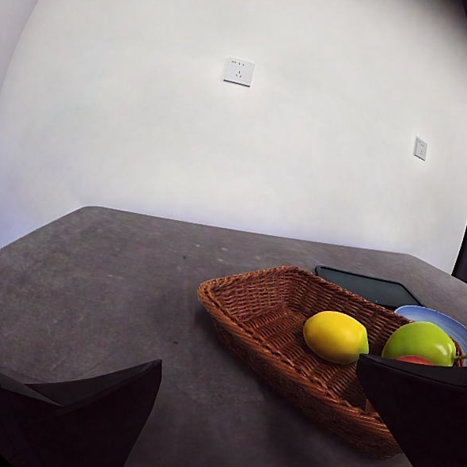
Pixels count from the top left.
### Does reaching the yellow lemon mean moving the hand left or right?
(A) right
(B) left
(A) right

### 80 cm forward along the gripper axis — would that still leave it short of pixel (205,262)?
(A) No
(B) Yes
(A) No

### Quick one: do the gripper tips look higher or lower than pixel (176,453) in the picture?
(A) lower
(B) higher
(B) higher

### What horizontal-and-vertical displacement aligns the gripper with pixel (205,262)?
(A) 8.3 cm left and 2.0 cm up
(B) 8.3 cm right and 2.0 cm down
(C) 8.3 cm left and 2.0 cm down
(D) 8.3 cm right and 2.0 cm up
(A) 8.3 cm left and 2.0 cm up

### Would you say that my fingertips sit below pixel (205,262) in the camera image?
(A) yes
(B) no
(A) yes

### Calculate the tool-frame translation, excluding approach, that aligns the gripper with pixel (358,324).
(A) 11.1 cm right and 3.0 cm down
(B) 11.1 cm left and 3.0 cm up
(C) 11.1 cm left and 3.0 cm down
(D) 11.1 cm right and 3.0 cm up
(A) 11.1 cm right and 3.0 cm down

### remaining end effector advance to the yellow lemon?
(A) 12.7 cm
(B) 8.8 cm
(A) 12.7 cm

